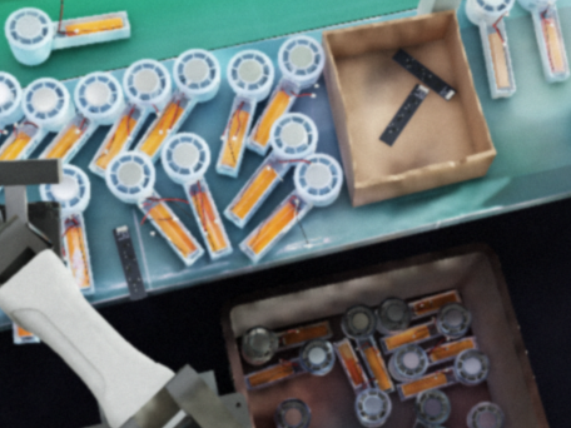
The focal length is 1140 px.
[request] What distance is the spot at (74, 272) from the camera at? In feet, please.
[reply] approx. 4.5 ft
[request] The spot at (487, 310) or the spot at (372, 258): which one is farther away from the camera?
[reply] the spot at (372, 258)
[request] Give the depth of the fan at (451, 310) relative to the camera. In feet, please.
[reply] approx. 6.2 ft
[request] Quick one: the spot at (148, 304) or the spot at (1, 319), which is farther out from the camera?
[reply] the spot at (148, 304)
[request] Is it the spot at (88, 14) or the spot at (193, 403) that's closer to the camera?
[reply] the spot at (193, 403)
